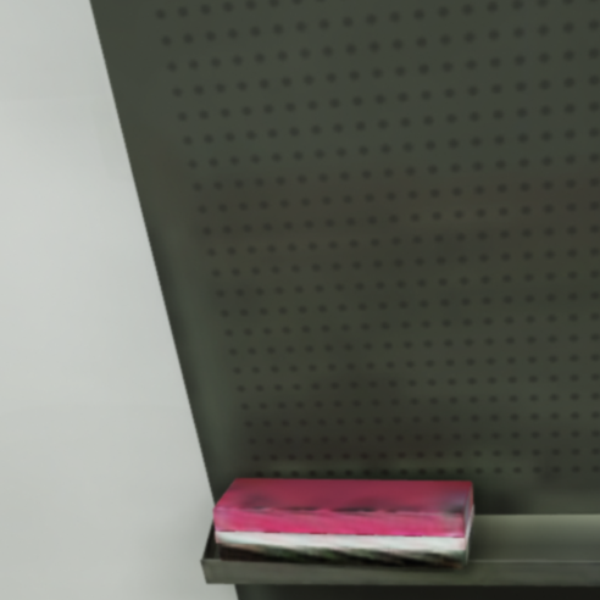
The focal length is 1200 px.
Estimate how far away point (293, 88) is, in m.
0.53
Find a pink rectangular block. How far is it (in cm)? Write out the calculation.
Pixel: (296, 523)
Opposite edges: (213, 521), (473, 525)
Span in the image = √((473 − 213)² + (525 − 521)²) = 260 px
Actual span ≈ 13.5 cm
Distance from the camera = focal length × actual span ÷ span in the image = 1200 × 13.5 ÷ 260 = 62.3 cm
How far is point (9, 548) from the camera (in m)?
0.74
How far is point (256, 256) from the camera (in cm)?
58.6
